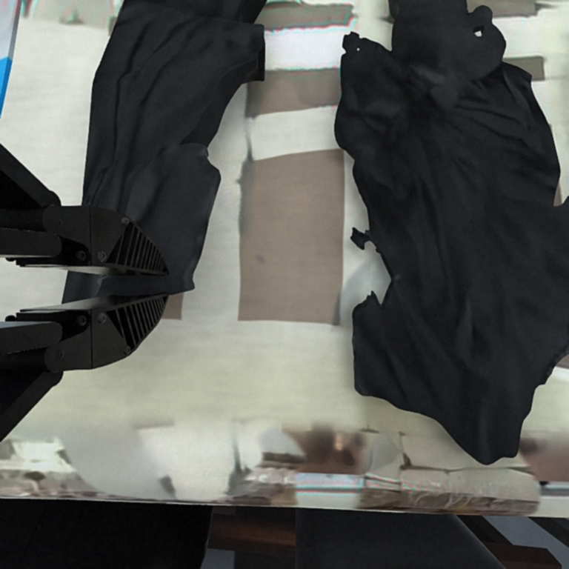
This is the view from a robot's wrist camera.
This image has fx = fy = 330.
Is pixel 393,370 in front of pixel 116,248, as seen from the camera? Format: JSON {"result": false}
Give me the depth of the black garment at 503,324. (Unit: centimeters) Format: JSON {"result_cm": 24}
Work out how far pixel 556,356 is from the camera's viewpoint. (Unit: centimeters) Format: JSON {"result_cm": 23}
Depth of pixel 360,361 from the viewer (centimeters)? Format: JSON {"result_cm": 24}
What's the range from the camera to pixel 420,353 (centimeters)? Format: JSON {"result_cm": 24}
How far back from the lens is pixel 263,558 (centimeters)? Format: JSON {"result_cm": 72}
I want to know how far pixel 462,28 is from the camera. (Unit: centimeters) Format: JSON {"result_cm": 29}
